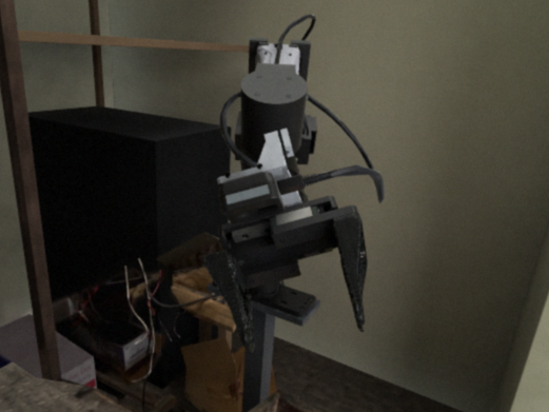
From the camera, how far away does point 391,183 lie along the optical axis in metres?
1.773

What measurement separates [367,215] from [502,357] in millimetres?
748

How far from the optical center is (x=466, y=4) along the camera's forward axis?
1.502 meters

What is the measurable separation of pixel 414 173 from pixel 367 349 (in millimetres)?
839

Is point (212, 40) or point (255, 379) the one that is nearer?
point (255, 379)

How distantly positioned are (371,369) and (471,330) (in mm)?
499

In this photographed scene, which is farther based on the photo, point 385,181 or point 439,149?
point 385,181

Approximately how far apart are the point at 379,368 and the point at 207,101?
1463mm

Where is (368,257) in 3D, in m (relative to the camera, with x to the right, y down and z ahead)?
(0.398, 0.220, 1.903)

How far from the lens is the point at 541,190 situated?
153.3 cm

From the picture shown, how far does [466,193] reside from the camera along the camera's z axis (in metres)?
1.649

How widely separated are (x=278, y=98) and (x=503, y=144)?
1.423 metres

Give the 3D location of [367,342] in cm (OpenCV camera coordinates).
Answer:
(41.9, 61.9, 201.3)

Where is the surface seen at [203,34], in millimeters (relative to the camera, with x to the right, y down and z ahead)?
(-319, -773, 2012)

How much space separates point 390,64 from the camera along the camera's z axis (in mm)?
1662

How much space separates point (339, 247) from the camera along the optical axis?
0.340m

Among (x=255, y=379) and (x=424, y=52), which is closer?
(x=255, y=379)

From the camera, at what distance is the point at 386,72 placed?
5.499 feet

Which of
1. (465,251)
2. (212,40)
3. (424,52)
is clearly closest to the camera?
(424,52)

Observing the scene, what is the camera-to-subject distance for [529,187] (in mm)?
1547

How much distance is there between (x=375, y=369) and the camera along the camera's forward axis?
2.027 metres

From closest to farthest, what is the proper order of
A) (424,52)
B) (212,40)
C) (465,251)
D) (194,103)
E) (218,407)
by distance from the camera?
(218,407) → (424,52) → (465,251) → (212,40) → (194,103)

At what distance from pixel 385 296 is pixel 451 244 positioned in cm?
36.6
